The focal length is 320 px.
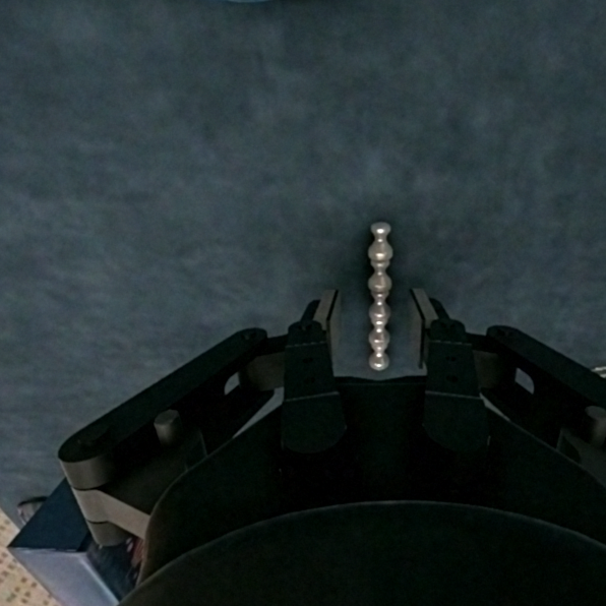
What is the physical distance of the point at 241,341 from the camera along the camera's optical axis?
4.47 inches

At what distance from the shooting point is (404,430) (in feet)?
0.223

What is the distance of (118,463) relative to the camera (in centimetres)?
7.9

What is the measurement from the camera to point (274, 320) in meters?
0.181

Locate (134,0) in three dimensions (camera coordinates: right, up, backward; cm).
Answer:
(-5.3, 10.5, -12.2)

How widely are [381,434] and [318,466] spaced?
18mm

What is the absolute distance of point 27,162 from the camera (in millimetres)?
163

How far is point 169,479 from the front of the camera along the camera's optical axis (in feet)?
0.251

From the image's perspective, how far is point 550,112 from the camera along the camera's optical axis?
10.3 centimetres

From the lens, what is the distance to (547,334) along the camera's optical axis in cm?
15.1

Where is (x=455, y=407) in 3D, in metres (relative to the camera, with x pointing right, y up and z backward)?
(0.032, -0.021, -0.060)

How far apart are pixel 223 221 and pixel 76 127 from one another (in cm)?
6.4

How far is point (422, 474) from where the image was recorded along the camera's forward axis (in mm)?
57

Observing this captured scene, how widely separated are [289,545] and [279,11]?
148 mm

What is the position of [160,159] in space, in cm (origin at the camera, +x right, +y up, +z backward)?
(-5.3, 6.1, -14.9)

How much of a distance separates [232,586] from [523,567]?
0.86 inches

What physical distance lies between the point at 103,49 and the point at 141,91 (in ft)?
0.054
